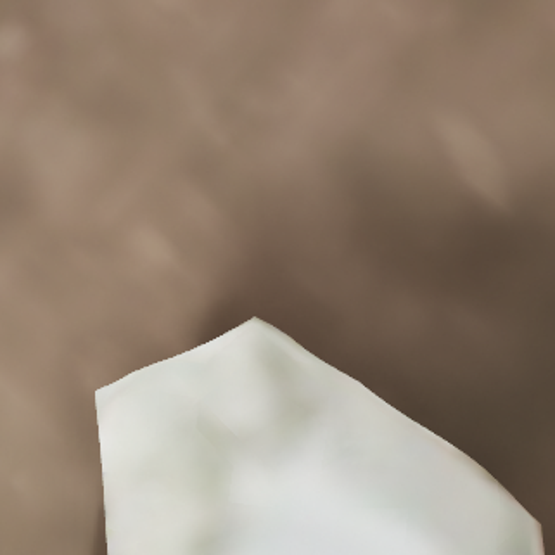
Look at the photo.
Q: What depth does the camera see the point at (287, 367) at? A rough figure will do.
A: 0.08 m.
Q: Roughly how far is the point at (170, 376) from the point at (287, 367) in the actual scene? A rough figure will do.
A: 0.01 m.
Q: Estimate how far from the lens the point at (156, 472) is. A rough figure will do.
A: 0.08 m.
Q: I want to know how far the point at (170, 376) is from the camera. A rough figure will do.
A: 0.08 m.
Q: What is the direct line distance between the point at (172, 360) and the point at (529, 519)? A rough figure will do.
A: 0.04 m.
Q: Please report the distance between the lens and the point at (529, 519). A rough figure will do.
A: 0.07 m.
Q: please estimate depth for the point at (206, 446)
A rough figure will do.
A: 0.07 m.
